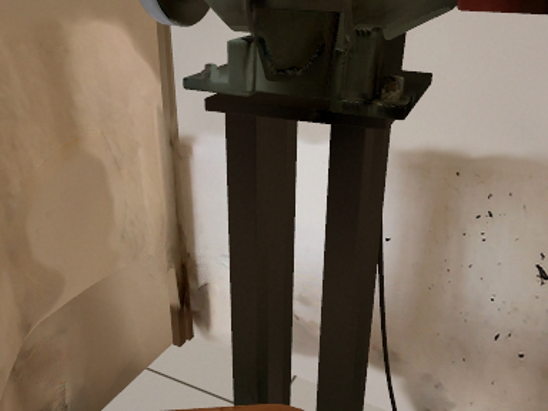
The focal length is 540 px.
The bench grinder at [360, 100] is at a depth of 0.392 meters.
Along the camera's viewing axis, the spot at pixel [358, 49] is 0.383 meters out.
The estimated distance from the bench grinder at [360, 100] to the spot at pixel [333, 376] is 0.281 meters.
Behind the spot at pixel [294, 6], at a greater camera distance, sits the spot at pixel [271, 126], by 0.138 meters.
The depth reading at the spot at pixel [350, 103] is 0.395 meters.
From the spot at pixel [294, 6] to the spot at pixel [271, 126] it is 0.156 meters.
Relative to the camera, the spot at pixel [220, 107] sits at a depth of 0.448 meters.
